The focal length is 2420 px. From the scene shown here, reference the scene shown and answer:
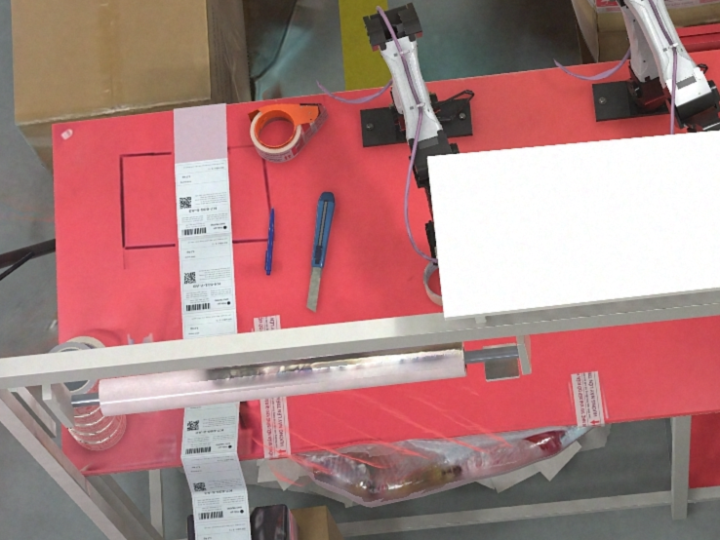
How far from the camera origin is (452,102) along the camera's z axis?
4.567 m

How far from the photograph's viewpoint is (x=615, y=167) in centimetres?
363.1

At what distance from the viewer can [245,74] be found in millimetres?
5527

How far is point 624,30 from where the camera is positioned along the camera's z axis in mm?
4681

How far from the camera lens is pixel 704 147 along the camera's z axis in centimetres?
362.5

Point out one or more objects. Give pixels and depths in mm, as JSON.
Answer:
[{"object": "blue utility knife", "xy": [326, 202], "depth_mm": 4527}, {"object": "orange tape dispenser", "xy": [300, 139], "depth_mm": 4554}, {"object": "clear plastic wrap", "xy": [407, 483], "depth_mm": 4326}, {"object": "white shipping label strip", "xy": [201, 184], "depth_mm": 4586}]

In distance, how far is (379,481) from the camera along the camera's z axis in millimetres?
4330

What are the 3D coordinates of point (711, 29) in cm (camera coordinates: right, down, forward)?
(67.3, -46.0, 463.2)

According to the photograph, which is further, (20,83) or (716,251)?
(20,83)

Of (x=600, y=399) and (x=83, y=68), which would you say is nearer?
(x=600, y=399)

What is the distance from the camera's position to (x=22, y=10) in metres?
5.074

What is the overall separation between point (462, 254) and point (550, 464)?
1604mm

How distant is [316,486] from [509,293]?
167.6 centimetres

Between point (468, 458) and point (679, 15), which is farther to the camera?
point (679, 15)

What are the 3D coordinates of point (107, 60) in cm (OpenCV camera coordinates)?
(-52.2, -43.3, 500.8)

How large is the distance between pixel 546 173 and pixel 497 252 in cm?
14.5

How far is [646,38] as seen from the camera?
13.721 feet

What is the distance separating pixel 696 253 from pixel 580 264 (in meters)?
0.171
